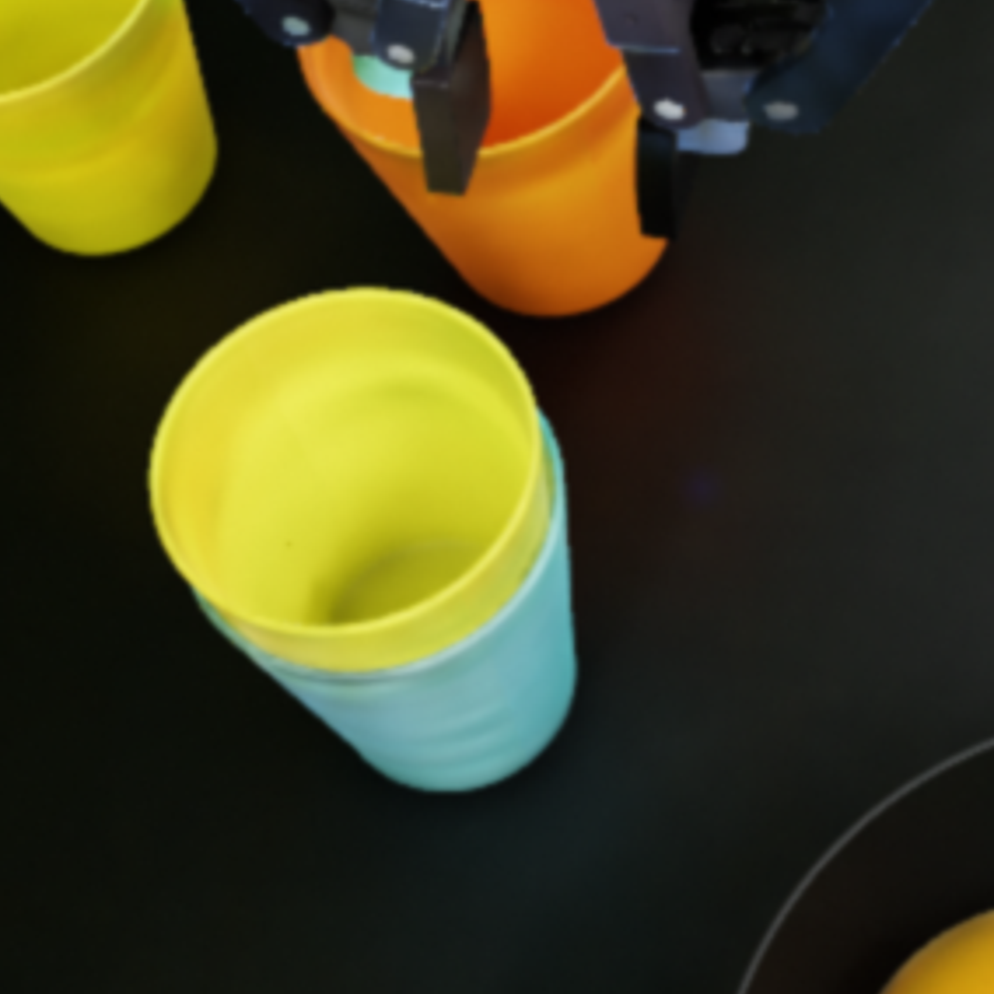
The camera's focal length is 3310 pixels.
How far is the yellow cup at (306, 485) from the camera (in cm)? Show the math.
Actual size: about 7.8 cm
Opposite edges: (151, 503), (542, 459)
Size in pixels = sqrt((542 - 151)^2 + (503 - 459)^2) = 393 px
Depth = focal length * actual size / size in pixels = 3310 * 7.8 / 393 = 65.7 cm
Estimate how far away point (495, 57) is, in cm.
78.5
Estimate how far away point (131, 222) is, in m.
0.805
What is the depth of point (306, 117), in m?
0.829
